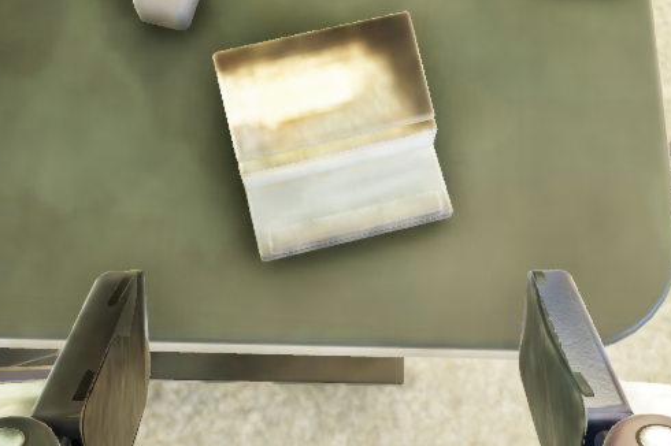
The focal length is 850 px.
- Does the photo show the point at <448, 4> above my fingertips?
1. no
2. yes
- 2. yes
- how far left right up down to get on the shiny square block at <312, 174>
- Left 0.6 cm; up 0.4 cm.
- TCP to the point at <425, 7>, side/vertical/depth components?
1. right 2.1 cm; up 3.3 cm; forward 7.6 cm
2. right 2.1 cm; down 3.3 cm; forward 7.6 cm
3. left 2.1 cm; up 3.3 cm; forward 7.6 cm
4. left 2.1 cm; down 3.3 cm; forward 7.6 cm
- 1. right 2.1 cm; up 3.3 cm; forward 7.6 cm
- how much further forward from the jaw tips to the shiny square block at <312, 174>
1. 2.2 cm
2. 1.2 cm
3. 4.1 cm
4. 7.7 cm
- 3. 4.1 cm
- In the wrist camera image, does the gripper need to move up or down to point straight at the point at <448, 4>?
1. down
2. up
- 2. up
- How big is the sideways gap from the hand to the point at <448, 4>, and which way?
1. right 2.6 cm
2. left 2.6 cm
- 1. right 2.6 cm
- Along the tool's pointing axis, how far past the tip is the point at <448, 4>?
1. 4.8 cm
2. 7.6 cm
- 2. 7.6 cm
